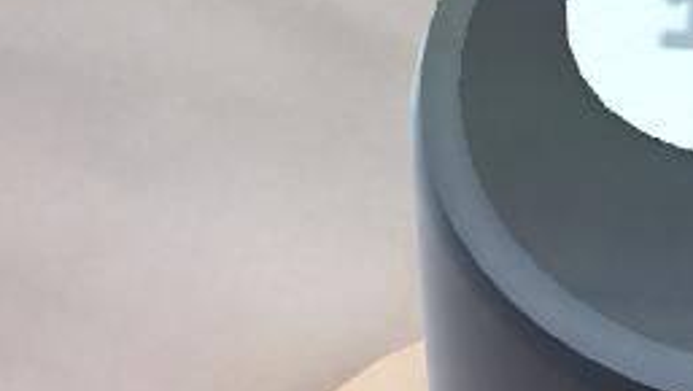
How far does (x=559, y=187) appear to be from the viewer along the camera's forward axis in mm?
383

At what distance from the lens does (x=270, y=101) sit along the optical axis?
0.60m

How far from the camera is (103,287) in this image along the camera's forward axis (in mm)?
588

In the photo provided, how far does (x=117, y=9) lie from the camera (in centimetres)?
61.0

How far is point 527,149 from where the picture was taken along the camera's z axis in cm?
38.5

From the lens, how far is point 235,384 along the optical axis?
57.9 centimetres

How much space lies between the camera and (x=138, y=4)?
611 millimetres

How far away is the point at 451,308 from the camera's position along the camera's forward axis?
0.39m

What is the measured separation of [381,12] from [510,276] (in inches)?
9.03

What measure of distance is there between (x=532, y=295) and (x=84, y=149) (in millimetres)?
225

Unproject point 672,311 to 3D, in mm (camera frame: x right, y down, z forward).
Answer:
(23, 8, 376)

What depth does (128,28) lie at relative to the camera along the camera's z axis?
1.997ft

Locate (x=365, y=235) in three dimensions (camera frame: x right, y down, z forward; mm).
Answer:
(2, 5, 589)

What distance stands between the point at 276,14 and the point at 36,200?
0.121 feet

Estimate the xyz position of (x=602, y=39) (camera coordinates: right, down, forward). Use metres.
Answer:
(0.019, -0.012, 0.390)
